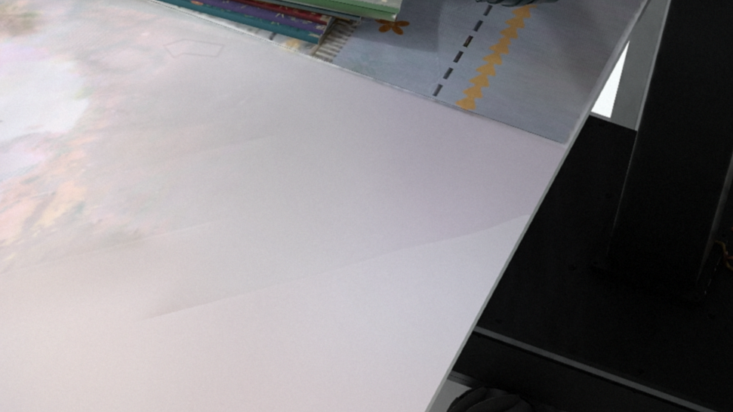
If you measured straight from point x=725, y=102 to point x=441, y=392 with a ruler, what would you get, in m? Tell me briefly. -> roughly 0.70 m
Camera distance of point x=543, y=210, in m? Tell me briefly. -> About 3.93 m.
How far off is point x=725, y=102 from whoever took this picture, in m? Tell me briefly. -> Looks like 3.59 m.
